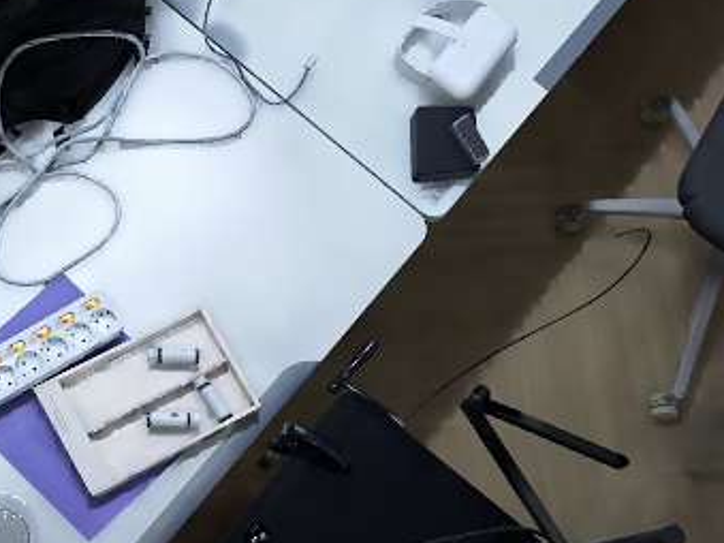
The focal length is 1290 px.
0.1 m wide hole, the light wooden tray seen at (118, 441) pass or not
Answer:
No
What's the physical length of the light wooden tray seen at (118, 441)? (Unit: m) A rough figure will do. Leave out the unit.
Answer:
0.3
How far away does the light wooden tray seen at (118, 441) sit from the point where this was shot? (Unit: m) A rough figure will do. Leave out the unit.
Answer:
1.9
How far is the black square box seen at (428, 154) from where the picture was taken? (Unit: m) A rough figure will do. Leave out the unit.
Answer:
2.1
